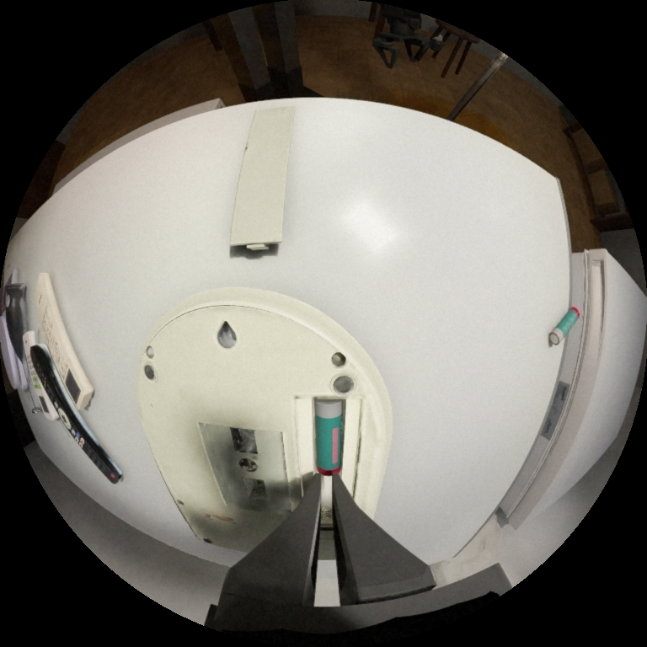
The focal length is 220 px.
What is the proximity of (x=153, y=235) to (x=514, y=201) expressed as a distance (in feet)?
0.898

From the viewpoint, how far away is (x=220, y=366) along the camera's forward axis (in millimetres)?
92

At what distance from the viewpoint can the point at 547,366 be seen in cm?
13.3

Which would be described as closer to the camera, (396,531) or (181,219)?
(181,219)

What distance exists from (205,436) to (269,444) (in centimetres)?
3.7

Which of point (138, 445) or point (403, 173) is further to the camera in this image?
point (138, 445)

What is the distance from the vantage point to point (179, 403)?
9.5cm

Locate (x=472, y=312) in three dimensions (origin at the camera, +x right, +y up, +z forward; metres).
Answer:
(0.098, 0.007, 0.126)

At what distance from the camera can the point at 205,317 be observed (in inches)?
3.51

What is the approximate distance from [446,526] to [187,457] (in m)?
0.291

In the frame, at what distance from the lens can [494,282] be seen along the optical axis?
4.84 inches

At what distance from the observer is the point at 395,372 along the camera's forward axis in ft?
0.429

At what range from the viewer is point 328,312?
12.6 centimetres

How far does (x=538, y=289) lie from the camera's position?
0.404 feet

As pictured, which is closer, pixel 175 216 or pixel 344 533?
pixel 344 533

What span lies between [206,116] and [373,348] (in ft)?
0.702

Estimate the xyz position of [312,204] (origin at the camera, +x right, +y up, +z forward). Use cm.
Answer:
(-0.7, 6.9, 11.7)
